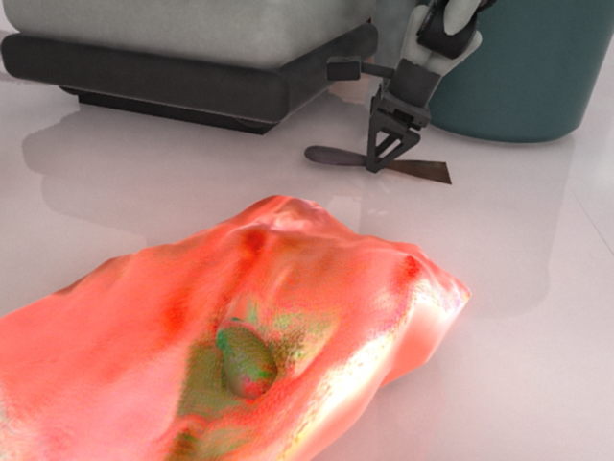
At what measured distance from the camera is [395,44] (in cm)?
120.3

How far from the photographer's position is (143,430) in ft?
1.02

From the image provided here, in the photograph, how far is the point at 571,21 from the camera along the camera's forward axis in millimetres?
777

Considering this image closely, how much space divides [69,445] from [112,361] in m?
0.06

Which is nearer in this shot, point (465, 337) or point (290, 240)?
point (290, 240)

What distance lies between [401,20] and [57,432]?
1073 mm

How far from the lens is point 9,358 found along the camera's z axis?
349 millimetres

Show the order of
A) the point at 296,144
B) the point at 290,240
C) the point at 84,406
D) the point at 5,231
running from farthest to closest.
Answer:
the point at 296,144
the point at 5,231
the point at 290,240
the point at 84,406

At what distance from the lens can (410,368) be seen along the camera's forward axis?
15.35 inches

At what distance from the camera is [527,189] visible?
0.74 m

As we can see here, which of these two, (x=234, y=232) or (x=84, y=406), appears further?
(x=234, y=232)

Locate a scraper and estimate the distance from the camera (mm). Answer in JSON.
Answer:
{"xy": [431, 169], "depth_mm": 779}

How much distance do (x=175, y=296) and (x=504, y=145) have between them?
65.7cm

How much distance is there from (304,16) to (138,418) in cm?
60.8

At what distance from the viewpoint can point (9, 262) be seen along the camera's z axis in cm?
54.1

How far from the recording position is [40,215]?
0.62 meters

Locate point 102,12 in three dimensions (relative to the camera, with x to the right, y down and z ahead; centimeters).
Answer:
(-28.3, -30.1, 78.7)

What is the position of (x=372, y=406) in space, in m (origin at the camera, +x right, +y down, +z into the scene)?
(0.047, 0.125, 0.404)
